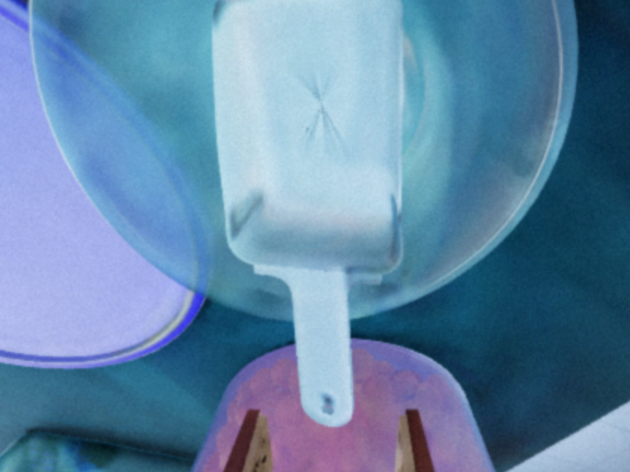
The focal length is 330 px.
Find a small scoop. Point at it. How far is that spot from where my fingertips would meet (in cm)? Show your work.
Where the fingertips would meet: pixel (333, 440), depth ≈ 9.9 cm
Small scoop: pixel (322, 111), depth ≈ 11.1 cm
Ahead = object depth - fingertip depth = 11.1 - 9.9 = 1.2 cm
Right of the fingertips ≈ -0.5 cm
Down from the fingertips ≈ -10.1 cm
Distance = sqrt(ahead^2 + right^2 + down^2) = sqrt(1.2^2 + (-0.5)^2 + (-10.1)^2) = 10.2 cm
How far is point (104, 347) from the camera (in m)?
0.19
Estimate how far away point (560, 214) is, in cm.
15.4
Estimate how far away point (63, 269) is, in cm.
16.5
